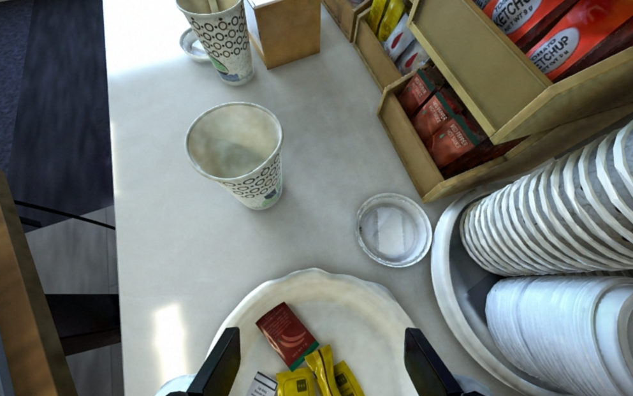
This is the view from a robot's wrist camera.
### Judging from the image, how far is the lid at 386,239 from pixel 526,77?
19.1 centimetres.

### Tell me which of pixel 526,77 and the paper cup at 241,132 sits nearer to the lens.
Pixel 526,77.

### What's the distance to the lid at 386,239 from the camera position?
27.8 centimetres.

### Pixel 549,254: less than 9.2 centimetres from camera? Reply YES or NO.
NO.

